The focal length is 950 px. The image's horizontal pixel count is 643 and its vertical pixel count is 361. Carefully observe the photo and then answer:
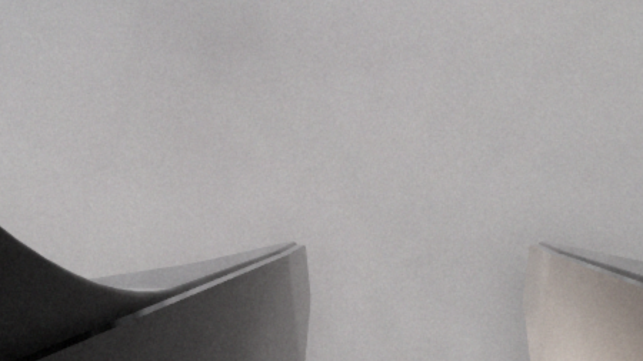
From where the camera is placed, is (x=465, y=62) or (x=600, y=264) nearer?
(x=600, y=264)

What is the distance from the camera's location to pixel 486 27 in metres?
0.202

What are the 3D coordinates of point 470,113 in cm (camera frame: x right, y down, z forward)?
(3.1, -1.4, 19.3)

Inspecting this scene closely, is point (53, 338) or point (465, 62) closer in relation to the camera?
point (53, 338)

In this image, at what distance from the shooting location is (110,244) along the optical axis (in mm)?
179

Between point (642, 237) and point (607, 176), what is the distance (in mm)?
14

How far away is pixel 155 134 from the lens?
18.9cm

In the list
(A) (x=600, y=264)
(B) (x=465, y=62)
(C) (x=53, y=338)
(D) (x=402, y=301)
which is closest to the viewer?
(C) (x=53, y=338)

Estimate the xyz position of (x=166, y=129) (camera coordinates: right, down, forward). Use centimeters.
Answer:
(-3.0, -1.0, 19.0)

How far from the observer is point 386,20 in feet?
0.662

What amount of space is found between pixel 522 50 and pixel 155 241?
0.086 m

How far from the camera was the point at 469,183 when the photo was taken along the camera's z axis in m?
0.186

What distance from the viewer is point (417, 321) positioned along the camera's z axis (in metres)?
0.174

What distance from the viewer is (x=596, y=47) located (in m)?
0.200

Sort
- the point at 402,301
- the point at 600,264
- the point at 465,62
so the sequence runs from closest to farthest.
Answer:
the point at 600,264 → the point at 402,301 → the point at 465,62

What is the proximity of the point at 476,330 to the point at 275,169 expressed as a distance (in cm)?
5.0

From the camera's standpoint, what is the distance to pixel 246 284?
0.087 metres

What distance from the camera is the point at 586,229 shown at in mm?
183

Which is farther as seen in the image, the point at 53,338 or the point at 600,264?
the point at 600,264

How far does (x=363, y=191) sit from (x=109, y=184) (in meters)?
0.048

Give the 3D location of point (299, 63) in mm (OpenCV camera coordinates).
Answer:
(-5, -24, 197)

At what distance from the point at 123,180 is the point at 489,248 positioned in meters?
0.071

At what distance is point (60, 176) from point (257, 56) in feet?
0.150
